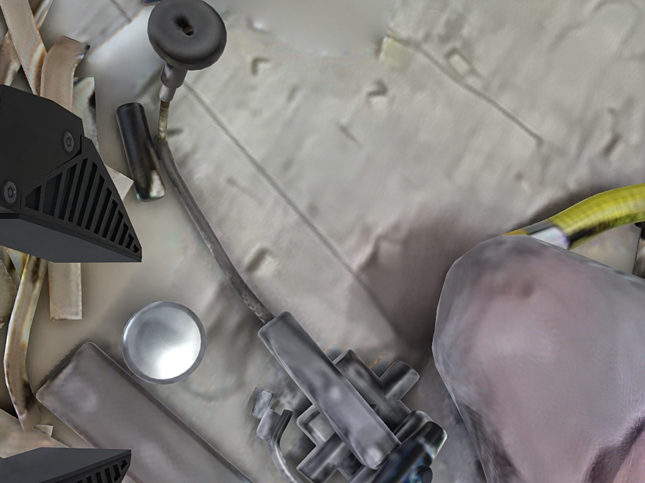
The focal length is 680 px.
How far away does the small black cylinder at <139, 138> sit from the point where this was shot? -> 300 millimetres.
distance from camera to the grey metal fixture at <394, 439>? -> 275 millimetres.
I want to know how far the round metallic cap at <173, 346> is from the camera. -> 250 millimetres.
I want to know how far the spot at <496, 377> is from the camera. -> 273 millimetres.
